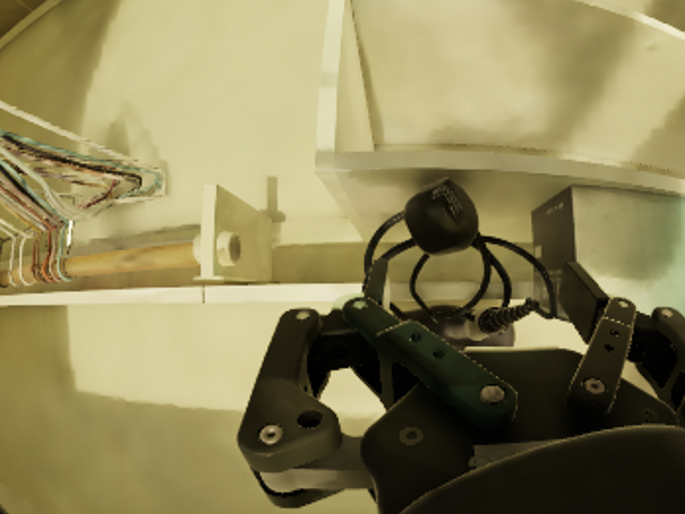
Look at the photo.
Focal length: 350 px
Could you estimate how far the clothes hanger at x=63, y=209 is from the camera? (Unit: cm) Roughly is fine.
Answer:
47
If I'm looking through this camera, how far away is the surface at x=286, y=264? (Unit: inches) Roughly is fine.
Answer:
25
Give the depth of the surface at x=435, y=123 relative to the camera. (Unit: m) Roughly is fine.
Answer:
0.53
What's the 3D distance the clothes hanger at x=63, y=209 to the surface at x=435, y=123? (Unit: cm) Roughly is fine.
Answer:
63
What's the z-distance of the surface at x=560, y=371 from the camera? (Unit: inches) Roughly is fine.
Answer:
3
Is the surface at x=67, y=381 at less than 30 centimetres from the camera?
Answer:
No.
